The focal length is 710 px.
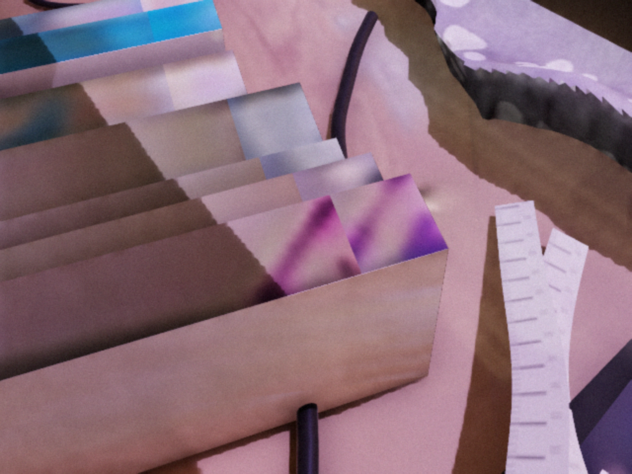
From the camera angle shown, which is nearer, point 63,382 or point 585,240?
point 63,382

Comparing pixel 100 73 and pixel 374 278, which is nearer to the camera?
pixel 374 278

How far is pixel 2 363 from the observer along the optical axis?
14.8 centimetres

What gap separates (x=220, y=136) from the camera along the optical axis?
19.5 centimetres

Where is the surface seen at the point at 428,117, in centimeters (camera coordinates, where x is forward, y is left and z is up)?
(28.7, -4.5, 4.8)

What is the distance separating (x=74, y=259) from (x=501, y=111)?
0.573ft

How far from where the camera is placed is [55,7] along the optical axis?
34.1cm

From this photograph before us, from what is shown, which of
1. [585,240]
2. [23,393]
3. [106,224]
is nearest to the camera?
[23,393]

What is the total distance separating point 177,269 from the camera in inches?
6.42

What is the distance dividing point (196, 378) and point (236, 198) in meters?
0.045

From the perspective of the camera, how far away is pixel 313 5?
34.4cm

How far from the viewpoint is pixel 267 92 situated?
205 mm

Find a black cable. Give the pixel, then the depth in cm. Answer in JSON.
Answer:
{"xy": [351, 74], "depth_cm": 29.6}

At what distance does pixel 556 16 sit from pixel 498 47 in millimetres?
25

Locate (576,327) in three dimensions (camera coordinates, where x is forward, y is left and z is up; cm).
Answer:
(21.9, -8.0, -2.8)

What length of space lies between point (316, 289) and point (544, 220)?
120mm

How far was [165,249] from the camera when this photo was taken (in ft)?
0.546

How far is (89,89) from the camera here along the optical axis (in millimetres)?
210
